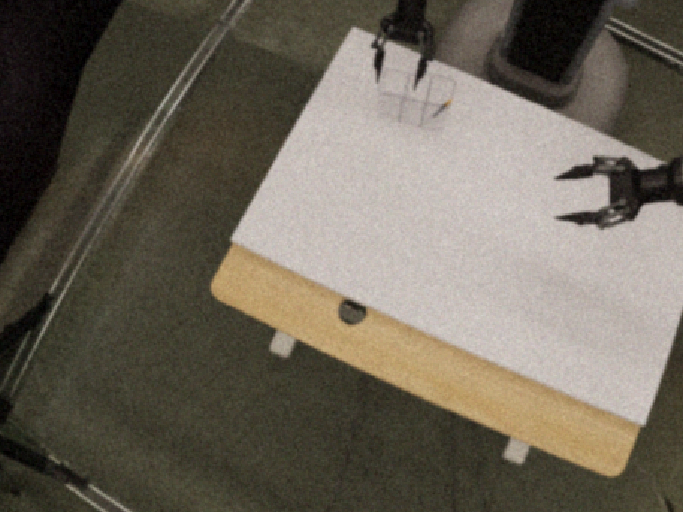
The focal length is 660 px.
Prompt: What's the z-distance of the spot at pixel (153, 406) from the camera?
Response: About 1.75 metres

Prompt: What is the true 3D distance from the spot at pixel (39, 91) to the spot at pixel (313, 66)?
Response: About 0.87 metres

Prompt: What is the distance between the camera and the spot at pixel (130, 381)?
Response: About 1.77 metres

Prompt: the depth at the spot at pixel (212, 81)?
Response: About 2.01 metres

